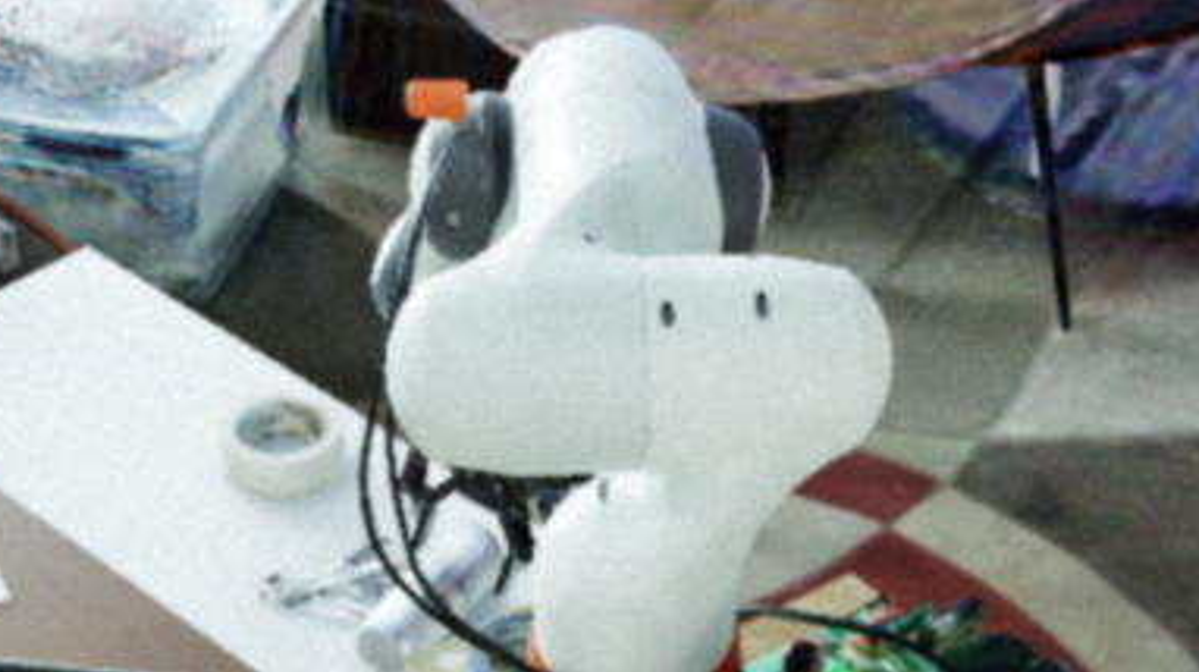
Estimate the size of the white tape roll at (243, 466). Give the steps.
Real span ≈ 10.8 cm
Edges: (220, 444), (345, 444)
Apparent span = 345 − 220 = 125 px
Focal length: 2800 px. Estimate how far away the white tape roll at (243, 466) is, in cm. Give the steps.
Distance = focal length × real span / apparent span = 2800 × 10.8 / 125 = 241.9 cm
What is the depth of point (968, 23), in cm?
288.1
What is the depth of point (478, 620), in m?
2.325
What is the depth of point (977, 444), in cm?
319.3
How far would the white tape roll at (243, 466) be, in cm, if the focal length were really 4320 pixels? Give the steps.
Distance = focal length × real span / apparent span = 4320 × 10.8 / 125 = 373.2 cm
